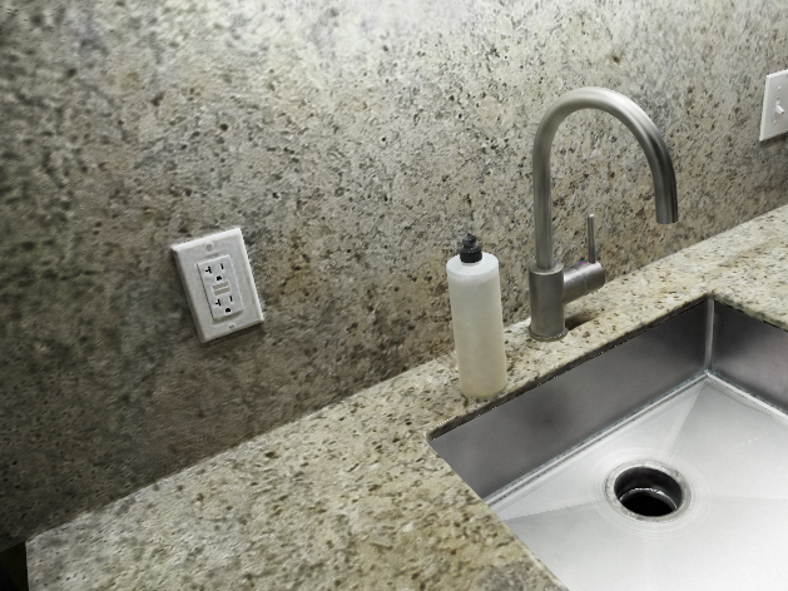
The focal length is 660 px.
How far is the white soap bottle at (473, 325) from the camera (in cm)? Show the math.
Actual size ≈ 5.9 cm
Opposite edges: (453, 327), (502, 323)
Size in pixels = sqrt((502 - 453)^2 + (327 - 323)^2) = 49 px
Distance = focal length * actual size / size in pixels = 660 * 5.9 / 49 = 79.5 cm
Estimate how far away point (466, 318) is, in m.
0.775
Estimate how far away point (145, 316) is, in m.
0.670
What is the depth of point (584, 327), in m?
0.955
